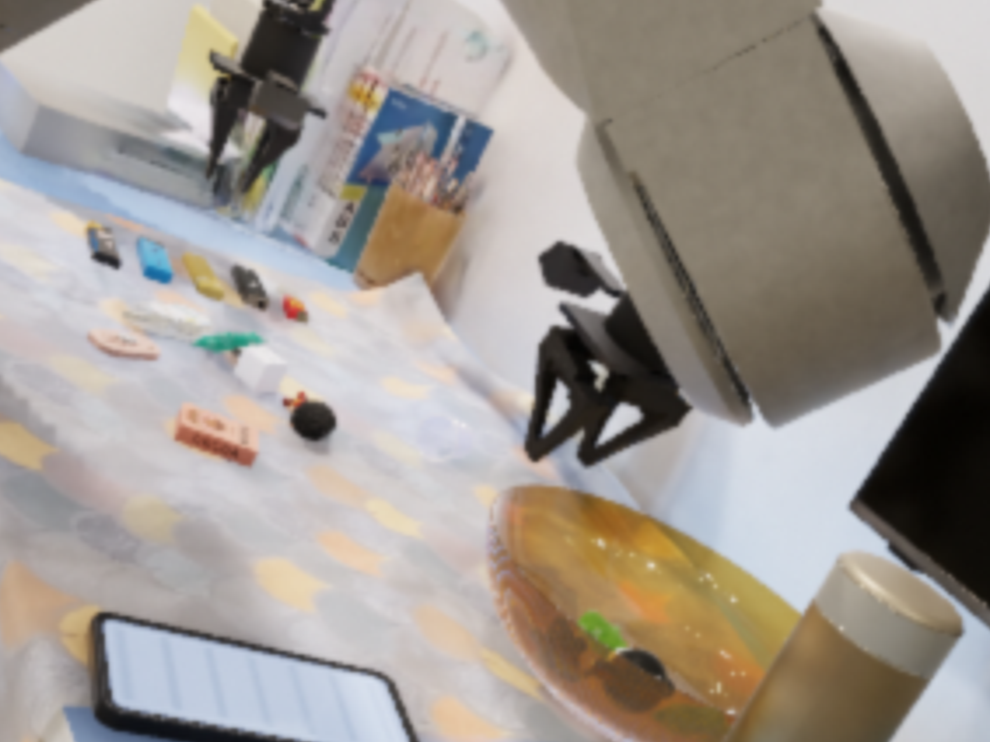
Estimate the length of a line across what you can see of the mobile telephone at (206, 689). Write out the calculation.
Physical span ≈ 16.8 cm
Edges: (88, 666), (415, 732)
Apparent span = √((415 − 88)² + (732 − 666)²) = 334 px
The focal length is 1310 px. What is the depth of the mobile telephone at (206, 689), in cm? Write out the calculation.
Depth = focal length × physical span ÷ apparent span = 1310 × 16.8 ÷ 334 = 65.9 cm
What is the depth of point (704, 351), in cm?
35.9
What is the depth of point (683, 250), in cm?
34.4
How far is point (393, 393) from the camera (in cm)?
118.3
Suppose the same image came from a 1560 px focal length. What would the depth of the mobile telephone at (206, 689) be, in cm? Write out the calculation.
Depth = focal length × physical span ÷ apparent span = 1560 × 16.8 ÷ 334 = 78.5 cm
